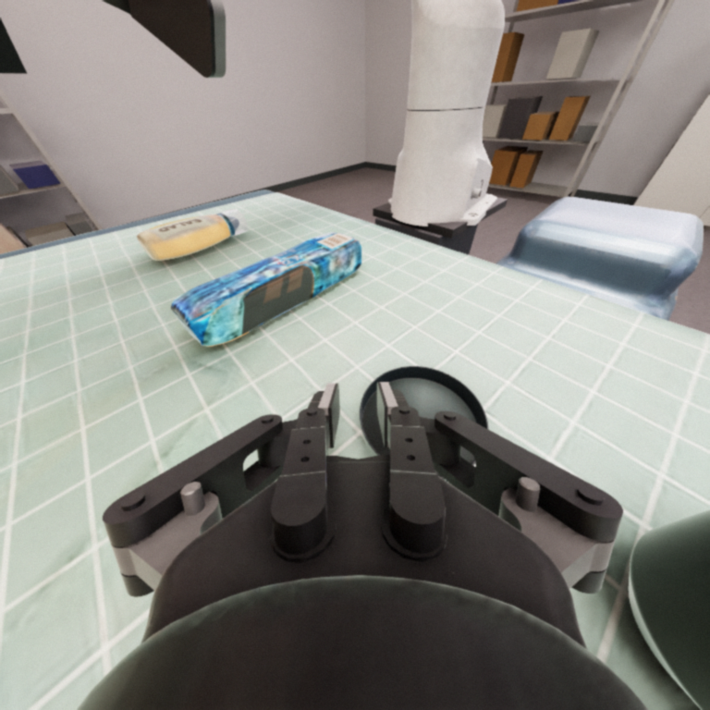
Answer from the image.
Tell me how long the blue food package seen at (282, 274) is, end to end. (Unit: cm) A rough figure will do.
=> approx. 21cm
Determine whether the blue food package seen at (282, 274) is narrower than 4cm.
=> nope
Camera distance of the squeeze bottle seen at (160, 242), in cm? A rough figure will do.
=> approx. 35cm
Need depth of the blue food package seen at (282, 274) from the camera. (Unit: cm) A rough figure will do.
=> approx. 25cm
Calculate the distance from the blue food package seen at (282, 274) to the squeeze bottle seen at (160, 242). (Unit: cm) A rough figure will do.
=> approx. 24cm
